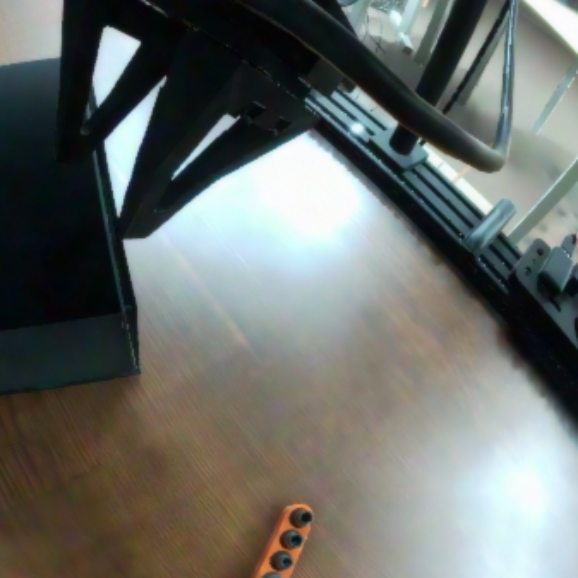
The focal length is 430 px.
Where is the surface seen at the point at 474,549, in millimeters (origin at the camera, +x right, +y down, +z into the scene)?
(127, 172, 235)

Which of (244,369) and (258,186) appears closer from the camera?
(244,369)

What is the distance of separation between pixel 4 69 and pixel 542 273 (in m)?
0.420

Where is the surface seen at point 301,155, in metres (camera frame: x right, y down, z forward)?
(0.012, -0.117, 0.370)

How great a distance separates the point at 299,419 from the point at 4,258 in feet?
0.598

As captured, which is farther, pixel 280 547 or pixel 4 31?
pixel 4 31

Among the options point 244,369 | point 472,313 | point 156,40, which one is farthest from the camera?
point 472,313

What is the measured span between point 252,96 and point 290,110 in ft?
0.081

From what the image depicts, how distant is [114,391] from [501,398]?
0.269 meters

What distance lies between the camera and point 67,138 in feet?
0.478

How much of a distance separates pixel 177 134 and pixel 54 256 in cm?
9.4

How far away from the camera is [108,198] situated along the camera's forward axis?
0.639 ft

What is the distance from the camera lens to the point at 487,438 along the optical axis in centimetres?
27.8

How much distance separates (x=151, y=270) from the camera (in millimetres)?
272

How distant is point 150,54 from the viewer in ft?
0.517

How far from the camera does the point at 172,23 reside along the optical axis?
145 mm

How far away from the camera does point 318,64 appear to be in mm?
108

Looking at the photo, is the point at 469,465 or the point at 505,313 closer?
the point at 469,465

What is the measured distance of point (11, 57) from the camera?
0.342 m

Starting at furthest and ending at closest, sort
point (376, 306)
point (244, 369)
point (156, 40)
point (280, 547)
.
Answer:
point (376, 306) > point (244, 369) > point (280, 547) > point (156, 40)

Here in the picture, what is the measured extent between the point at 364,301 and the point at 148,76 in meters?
0.211

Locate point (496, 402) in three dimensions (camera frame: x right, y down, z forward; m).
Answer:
(0.156, 0.088, 0.295)

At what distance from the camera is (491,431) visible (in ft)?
0.925
